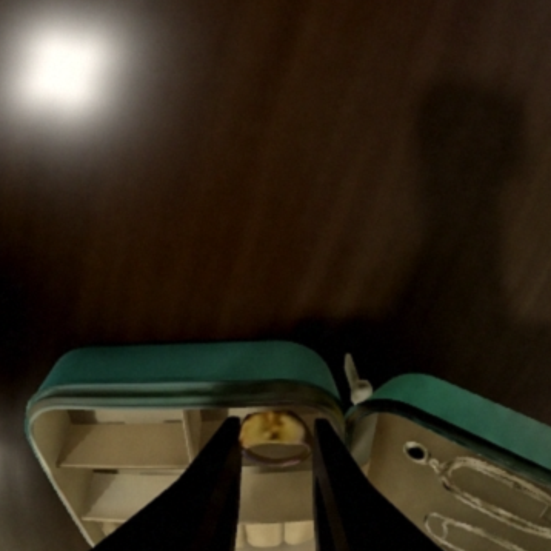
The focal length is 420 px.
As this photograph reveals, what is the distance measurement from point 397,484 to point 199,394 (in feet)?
0.238

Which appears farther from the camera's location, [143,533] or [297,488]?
[297,488]

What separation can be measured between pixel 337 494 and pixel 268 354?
0.182 feet

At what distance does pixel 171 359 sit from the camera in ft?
0.376

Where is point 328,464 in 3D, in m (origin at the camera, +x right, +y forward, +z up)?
(0.010, 0.077, -0.037)

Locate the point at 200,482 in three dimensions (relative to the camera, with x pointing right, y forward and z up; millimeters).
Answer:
(-14, 69, -37)

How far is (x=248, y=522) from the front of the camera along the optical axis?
127 mm

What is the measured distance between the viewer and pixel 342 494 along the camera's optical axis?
0.214 feet

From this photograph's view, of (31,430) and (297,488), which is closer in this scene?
(31,430)

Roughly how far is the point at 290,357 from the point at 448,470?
0.184 ft

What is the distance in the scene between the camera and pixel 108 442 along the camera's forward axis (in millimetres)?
124

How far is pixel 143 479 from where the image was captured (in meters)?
0.143

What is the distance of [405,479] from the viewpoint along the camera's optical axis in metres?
0.117

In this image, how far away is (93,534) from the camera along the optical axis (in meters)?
0.130

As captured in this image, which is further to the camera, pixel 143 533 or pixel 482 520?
pixel 482 520

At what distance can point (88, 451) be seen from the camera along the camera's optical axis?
12.0 cm

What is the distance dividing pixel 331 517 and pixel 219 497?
2.2cm
